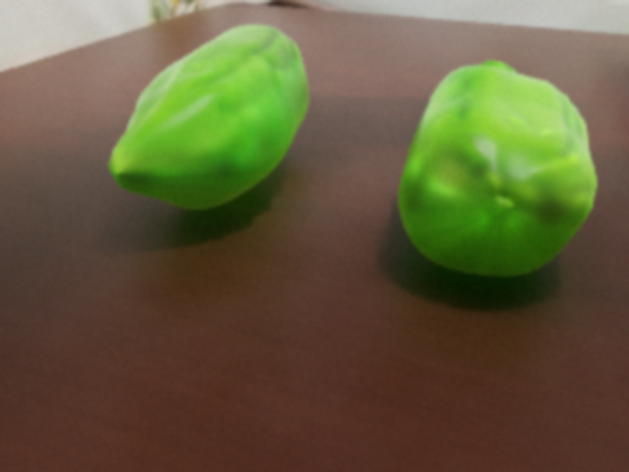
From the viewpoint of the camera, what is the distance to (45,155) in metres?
0.30

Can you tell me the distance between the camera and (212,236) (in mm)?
244

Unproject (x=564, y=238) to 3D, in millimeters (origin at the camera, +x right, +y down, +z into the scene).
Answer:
(59, 0, 213)

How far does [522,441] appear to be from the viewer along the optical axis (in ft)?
0.55

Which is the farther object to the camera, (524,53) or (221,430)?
(524,53)

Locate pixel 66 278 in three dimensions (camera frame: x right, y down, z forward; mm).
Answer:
(-67, 12, 212)

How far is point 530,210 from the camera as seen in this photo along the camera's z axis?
0.20 metres

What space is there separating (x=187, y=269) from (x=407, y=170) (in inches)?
2.55

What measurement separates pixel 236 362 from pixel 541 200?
0.266ft

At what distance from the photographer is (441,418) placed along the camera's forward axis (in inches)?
6.77

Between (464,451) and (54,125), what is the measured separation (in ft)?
0.78

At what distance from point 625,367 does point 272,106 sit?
0.390 feet

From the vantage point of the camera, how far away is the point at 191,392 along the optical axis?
0.17 metres

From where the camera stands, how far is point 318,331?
19.9cm

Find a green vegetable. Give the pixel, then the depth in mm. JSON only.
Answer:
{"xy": [208, 102], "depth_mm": 227}

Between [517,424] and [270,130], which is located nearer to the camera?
[517,424]

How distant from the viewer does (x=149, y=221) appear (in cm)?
25.0

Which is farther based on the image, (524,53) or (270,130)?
(524,53)
